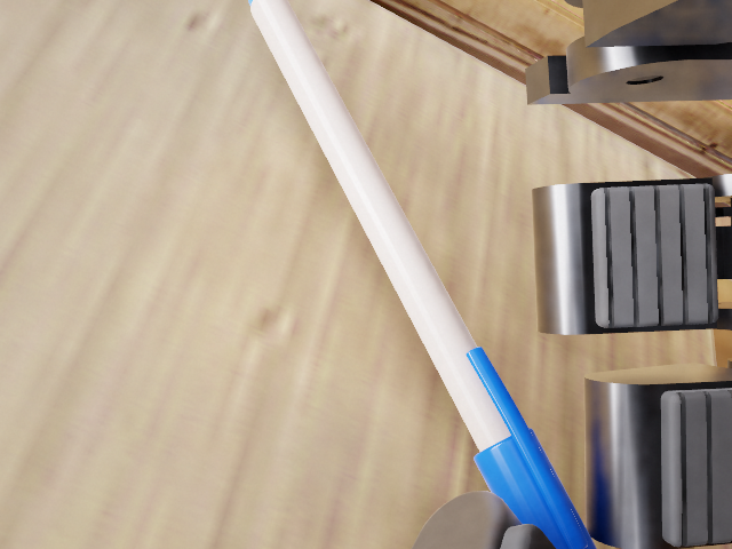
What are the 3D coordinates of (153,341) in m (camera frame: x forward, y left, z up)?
(0.117, 0.035, -0.011)

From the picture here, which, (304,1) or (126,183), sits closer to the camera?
(126,183)

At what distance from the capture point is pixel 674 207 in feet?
0.34

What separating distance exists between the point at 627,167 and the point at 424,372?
0.293 feet

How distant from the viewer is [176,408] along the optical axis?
0.11 m

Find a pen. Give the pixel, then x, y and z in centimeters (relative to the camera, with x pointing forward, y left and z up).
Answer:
[451,352], at (10.7, -1.3, -1.2)

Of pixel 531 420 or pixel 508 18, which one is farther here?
pixel 508 18

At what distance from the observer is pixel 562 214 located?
106mm

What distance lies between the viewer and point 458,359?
0.11 meters

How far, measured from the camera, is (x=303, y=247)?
0.14m

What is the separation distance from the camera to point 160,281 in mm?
122

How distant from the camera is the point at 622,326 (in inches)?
4.06

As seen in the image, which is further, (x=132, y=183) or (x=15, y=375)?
(x=132, y=183)

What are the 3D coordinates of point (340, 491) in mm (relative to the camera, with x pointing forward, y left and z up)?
(115, 4, -35)

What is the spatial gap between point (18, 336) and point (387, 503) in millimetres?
65

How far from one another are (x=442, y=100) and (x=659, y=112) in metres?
0.98

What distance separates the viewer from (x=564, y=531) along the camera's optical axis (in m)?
0.10

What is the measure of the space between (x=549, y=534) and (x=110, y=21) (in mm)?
127
